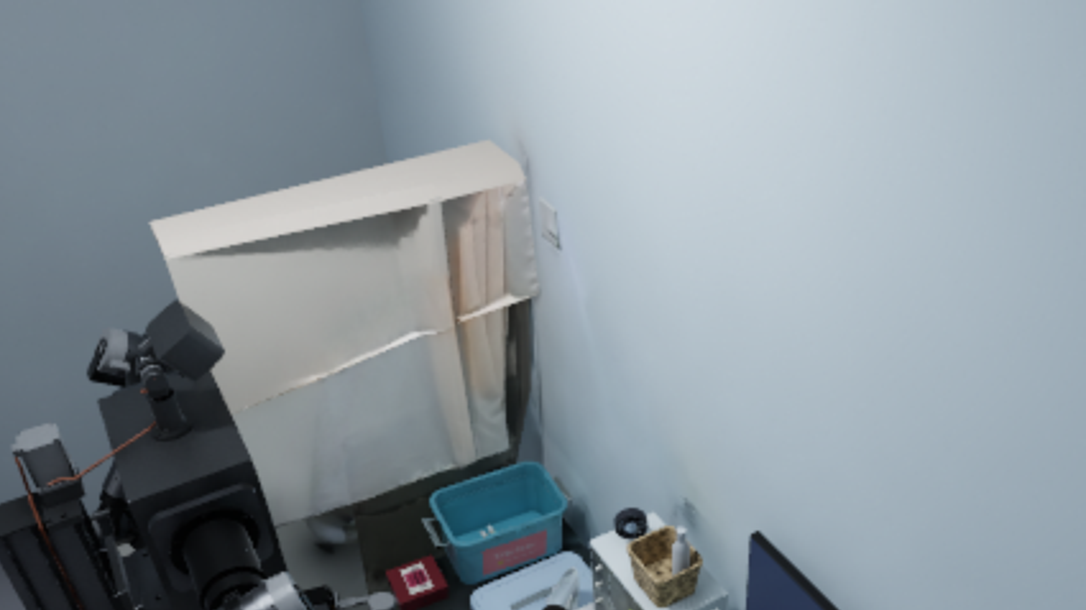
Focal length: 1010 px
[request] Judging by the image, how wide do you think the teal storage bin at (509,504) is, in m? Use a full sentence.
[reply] The width across the teal storage bin at (509,504) works out to 0.31 m.
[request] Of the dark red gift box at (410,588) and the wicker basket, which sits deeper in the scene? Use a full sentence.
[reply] In terms of distance to the camera, between the dark red gift box at (410,588) and the wicker basket the larger belongs to the dark red gift box.
